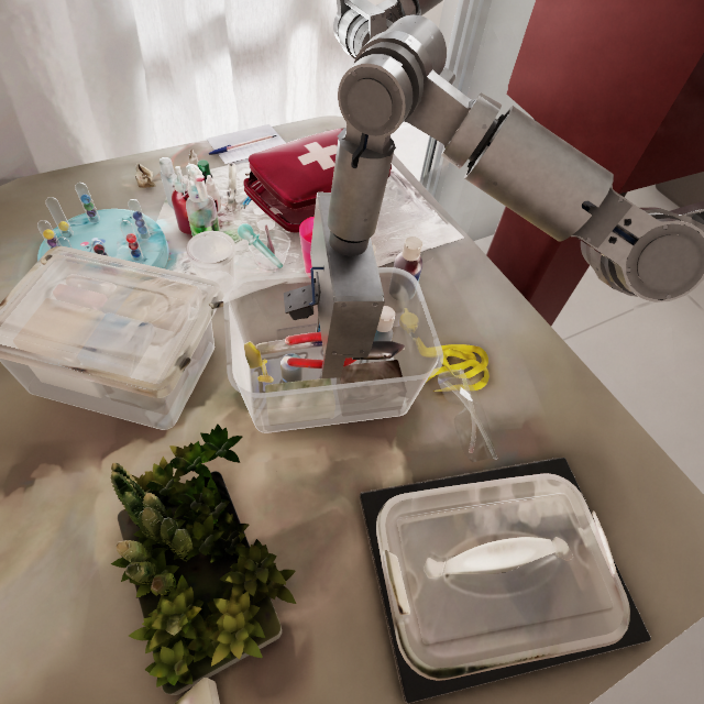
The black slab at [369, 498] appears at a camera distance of 595 mm.
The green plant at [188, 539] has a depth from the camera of 476 mm.
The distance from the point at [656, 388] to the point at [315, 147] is 1429 mm.
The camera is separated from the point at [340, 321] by 445 mm.
